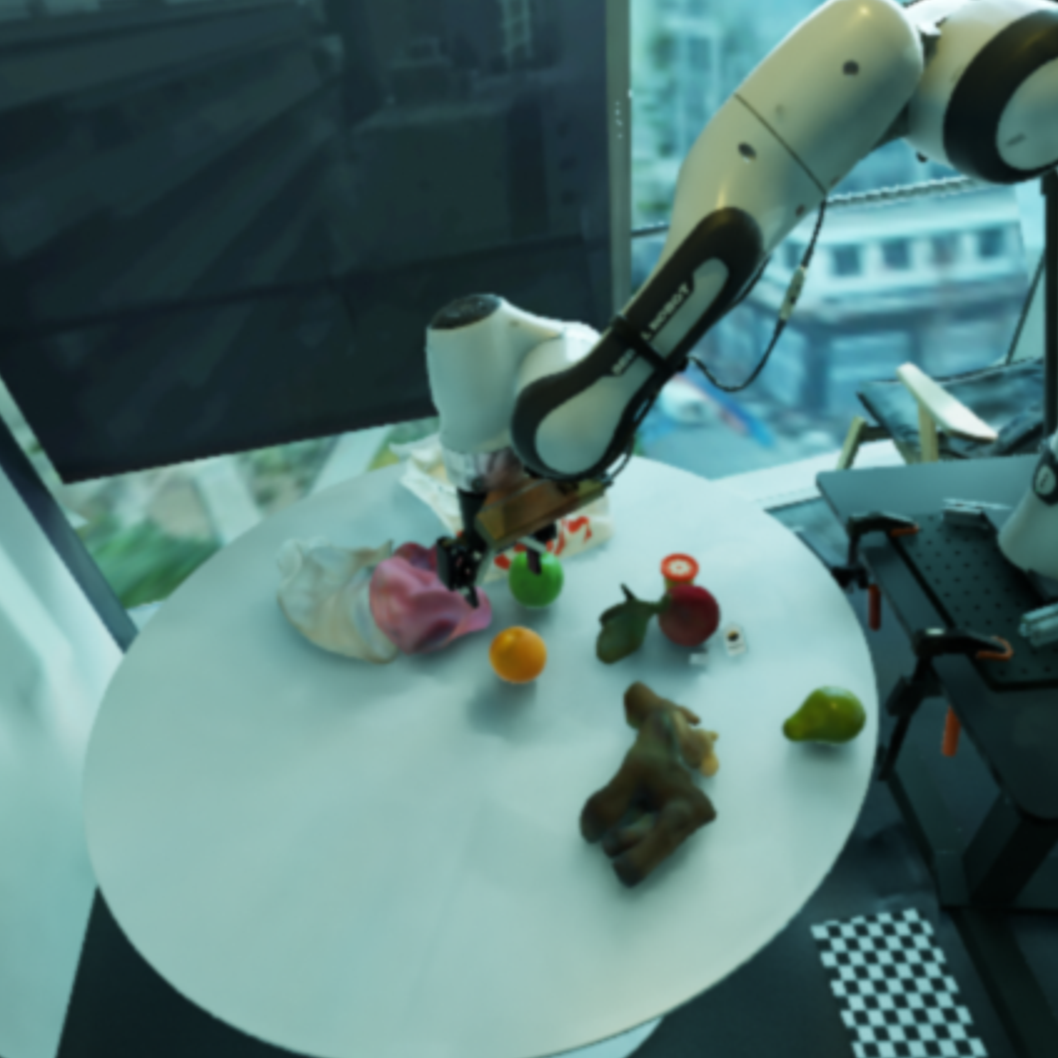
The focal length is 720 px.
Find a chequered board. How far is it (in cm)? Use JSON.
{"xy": [914, 1016], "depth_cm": 124.9}
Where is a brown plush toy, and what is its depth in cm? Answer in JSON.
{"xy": [615, 819], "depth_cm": 72.7}
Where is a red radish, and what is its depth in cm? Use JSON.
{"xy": [687, 612], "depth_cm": 90.4}
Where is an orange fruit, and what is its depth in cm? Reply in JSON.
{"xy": [520, 652], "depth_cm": 87.5}
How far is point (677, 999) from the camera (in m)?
0.62
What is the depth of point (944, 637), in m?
0.79
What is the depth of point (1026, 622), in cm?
81.4
